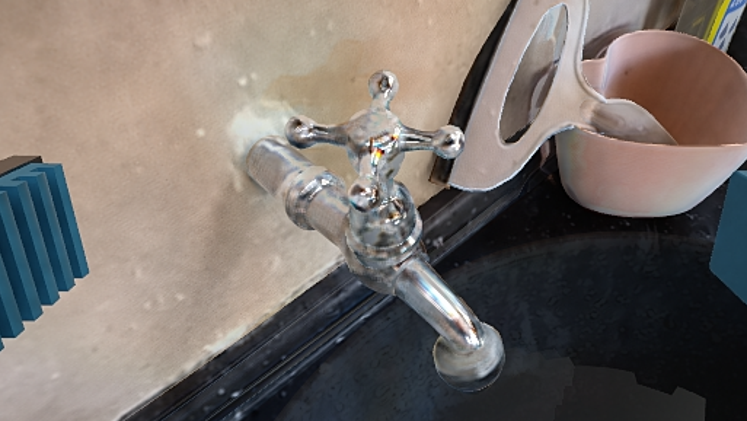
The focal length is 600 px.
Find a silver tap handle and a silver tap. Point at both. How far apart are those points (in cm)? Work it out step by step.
Silver tap handle: at (364, 144), depth ≈ 15.9 cm
Silver tap: at (479, 360), depth ≈ 20.2 cm
Gap in the image plane ≈ 7.1 cm
Depth gap = 20.2 − 15.9 = 4.3 cm
Distance = √(gap in the image plane² + depth gap²) = √(7.1² + 4.3²) = 8.3 cm
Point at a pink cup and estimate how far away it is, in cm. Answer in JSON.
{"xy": [717, 95], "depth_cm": 39.5}
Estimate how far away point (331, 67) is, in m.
0.248
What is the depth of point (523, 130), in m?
0.395
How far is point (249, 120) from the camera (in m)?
0.232
